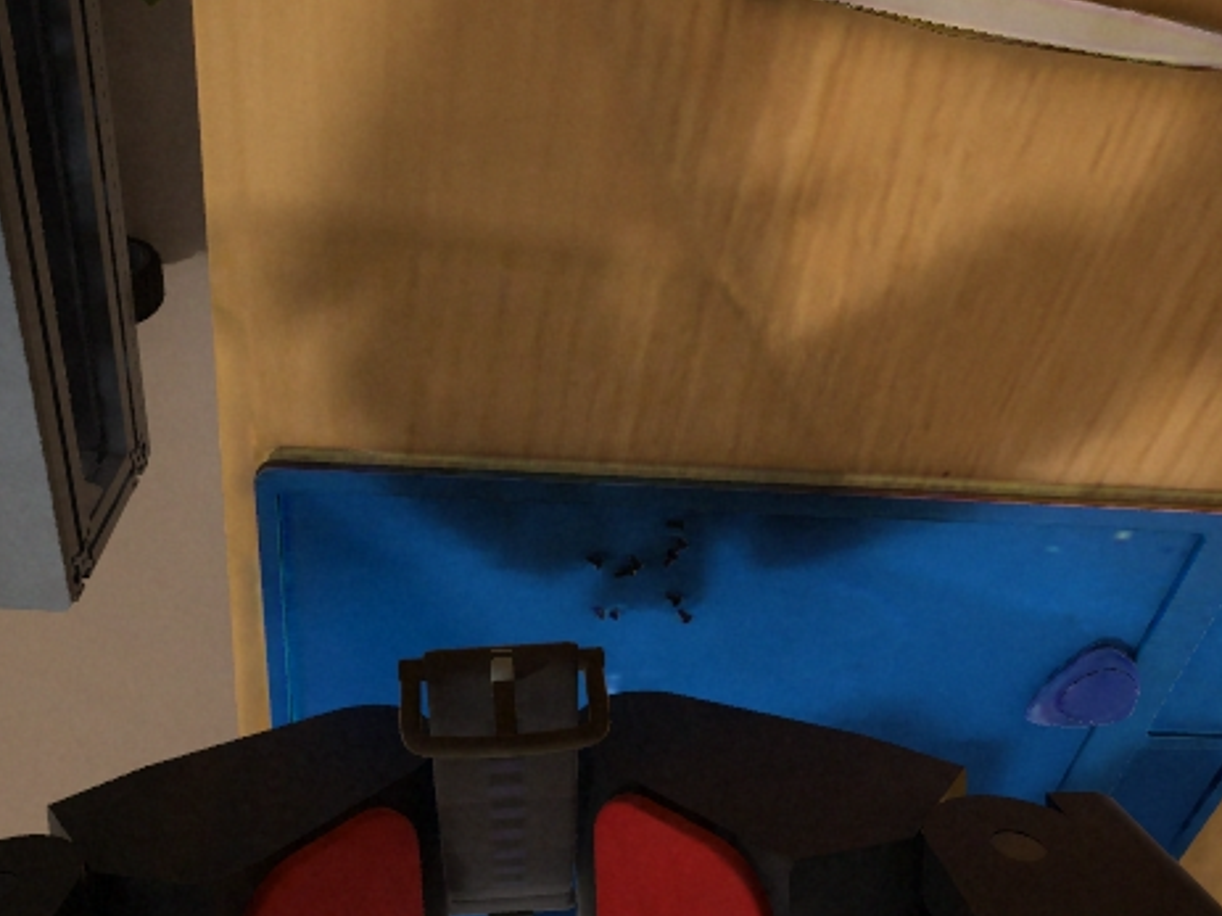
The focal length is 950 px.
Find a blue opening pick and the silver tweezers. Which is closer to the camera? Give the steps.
Blue opening pick: at (1080, 703), depth ≈ 20.9 cm
Silver tweezers: at (1091, 25), depth ≈ 13.6 cm
Comparison: 13.6 < 20.9
Closer: silver tweezers
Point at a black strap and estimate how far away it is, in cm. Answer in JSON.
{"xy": [513, 740], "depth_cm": 11.9}
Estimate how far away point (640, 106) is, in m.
0.147
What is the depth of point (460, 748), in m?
0.119
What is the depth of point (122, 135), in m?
0.903
